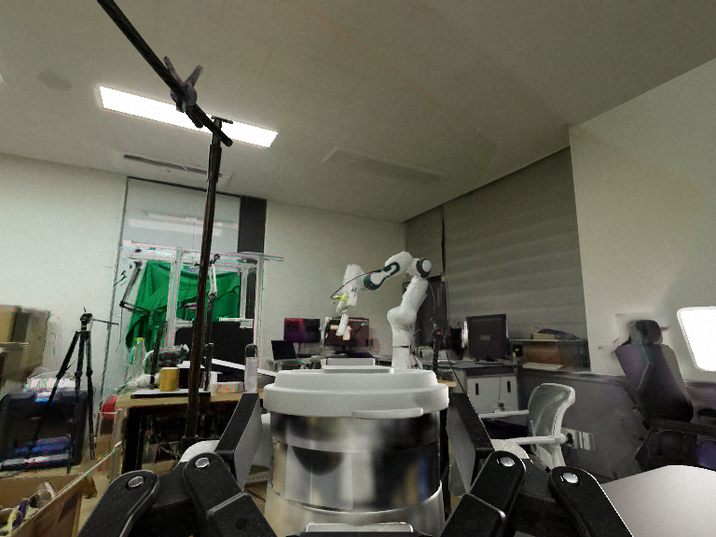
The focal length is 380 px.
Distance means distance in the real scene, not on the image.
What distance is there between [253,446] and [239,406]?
0.054 feet

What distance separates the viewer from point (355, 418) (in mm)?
138

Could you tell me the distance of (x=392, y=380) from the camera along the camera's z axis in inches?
5.93

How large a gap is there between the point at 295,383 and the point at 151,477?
5.7 cm

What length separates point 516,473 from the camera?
0.118 metres

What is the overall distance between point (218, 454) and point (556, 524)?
0.110 metres

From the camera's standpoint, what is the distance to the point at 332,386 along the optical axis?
148 millimetres

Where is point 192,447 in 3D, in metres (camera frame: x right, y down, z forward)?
(-0.059, 0.064, 0.135)

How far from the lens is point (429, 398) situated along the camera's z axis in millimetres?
152

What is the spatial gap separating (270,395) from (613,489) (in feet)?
2.758

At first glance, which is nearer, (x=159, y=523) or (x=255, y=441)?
(x=159, y=523)

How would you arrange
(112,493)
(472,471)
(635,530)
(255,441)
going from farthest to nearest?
(635,530)
(255,441)
(472,471)
(112,493)

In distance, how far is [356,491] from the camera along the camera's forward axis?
139mm

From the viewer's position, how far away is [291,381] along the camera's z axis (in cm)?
15.8

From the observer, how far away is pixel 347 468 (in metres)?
0.141

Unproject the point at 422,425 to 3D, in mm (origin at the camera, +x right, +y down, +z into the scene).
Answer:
(26, 64, 154)

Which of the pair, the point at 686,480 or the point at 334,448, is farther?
the point at 686,480

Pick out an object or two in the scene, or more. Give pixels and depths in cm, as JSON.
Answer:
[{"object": "flask lid", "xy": [327, 395], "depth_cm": 14.3}]
